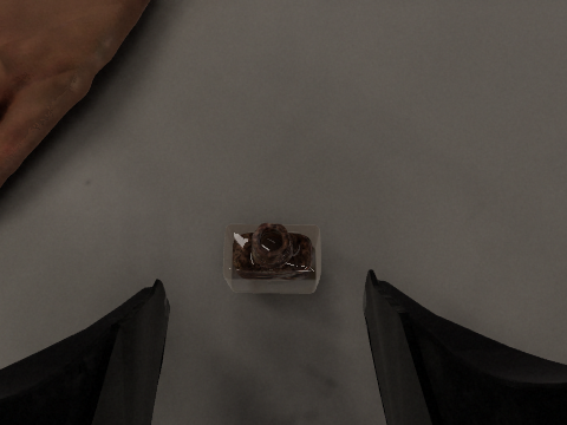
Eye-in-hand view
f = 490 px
Does the clear container @ (286, 249) sit beyond the 23cm mark from the camera?
=> No.
Is the spot at pixel (39, 420) out past 13cm from the camera?
=> No.
The spot at pixel (507, 314) to the clear container @ (286, 249), how far, in centimeters? No need to be exact.
=> 10cm.
Tell me the distance between the camera and the spot at pixel (527, 47). [centimeters] No need to be exact.
=> 24cm.
Tell me the distance between the spot at pixel (364, 123) and the spot at pixel (98, 269). [centimeters] No need to be exact.
=> 13cm.
Give me the depth of the spot at pixel (98, 269). [centimeters] No need to be exact.
=> 20cm.
Tell me how far into the scene the spot at pixel (514, 133) sits, measured from the camera. [centimeters] No need to be exact.
=> 22cm.
